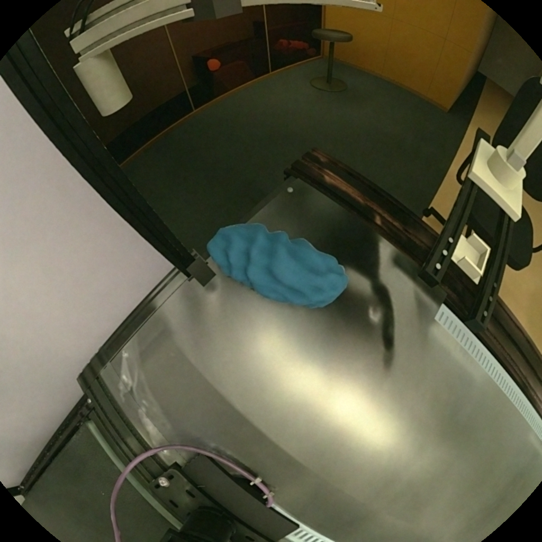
Question: depth check: point (x=116, y=82) beyond point (x=472, y=174)?
Options: Yes | No
Answer: No

Question: From where this photo was taken, how far away is point (x=191, y=202)?
Options: 77.7 cm | 139.1 cm | 249.1 cm
Answer: 139.1 cm

Question: Are the camera and point (x=259, y=281) separated by more than 50 cm?
Options: No | Yes
Answer: No

Question: Point (x=373, y=508) — depth?
Options: 7.0 cm | 18.9 cm | 11.5 cm | 4.3 cm
Answer: 18.9 cm

Question: What's the range from the camera to point (x=123, y=397)?
Options: 129.6 cm | 282.6 cm | 59.5 cm | 27.3 cm
Answer: 27.3 cm

Question: Is point (x=106, y=343) less than 61 cm from the camera?
Options: No | Yes
Answer: Yes

